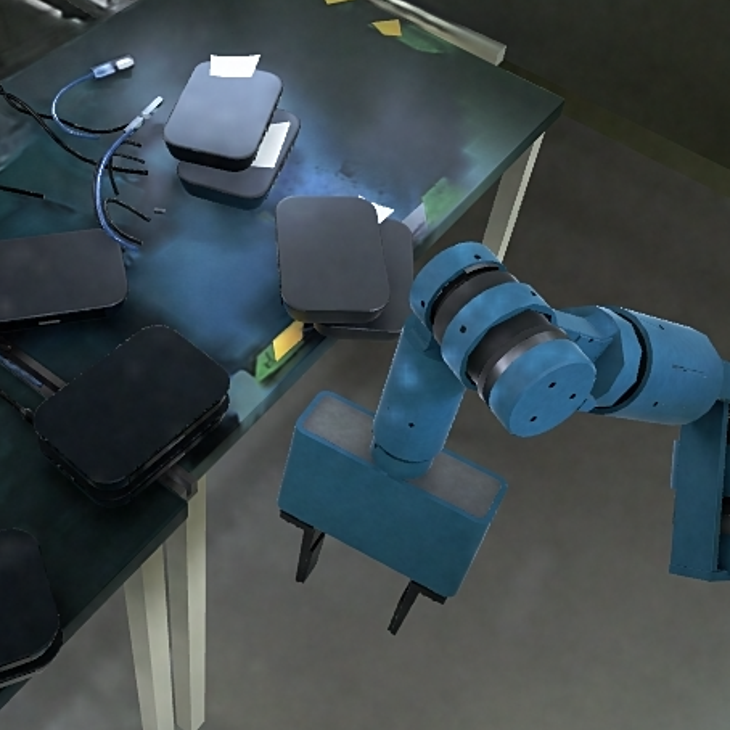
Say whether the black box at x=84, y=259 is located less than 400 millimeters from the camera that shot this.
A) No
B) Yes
A
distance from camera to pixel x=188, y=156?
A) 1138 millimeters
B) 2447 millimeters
A
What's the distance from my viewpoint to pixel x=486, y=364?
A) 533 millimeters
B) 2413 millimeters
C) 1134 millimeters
A
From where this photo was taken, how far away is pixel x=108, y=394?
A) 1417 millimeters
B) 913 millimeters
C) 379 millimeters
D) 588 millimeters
B
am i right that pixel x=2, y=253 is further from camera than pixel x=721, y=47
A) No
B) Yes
A
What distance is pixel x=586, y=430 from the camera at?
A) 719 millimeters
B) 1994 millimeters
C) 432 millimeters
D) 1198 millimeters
B
